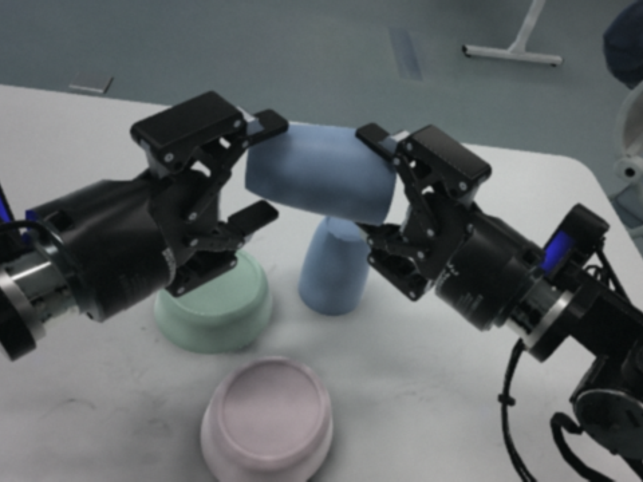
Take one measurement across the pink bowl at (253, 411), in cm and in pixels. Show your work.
Real size ≈ 10.6 cm
Edge pixels: (203, 419), (331, 419)
Size in the image = 331 − 203 = 128 px
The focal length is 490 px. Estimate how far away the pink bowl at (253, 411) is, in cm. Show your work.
Distance = focal length × real size ÷ size in the image = 490 × 10.6 ÷ 128 = 40.6 cm
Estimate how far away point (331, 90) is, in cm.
224.2
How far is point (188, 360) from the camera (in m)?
0.465
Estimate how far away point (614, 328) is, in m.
0.346
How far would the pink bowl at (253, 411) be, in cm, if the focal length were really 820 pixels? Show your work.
Distance = focal length × real size ÷ size in the image = 820 × 10.6 ÷ 128 = 67.9 cm
